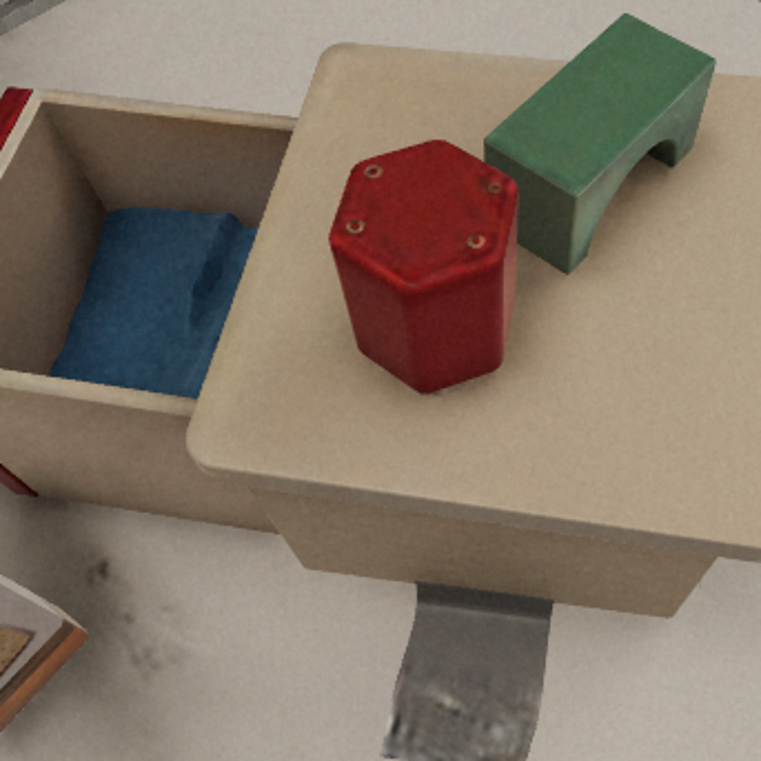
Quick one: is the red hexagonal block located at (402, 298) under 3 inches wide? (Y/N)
Y
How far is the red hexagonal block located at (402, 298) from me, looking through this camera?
6.7 inches
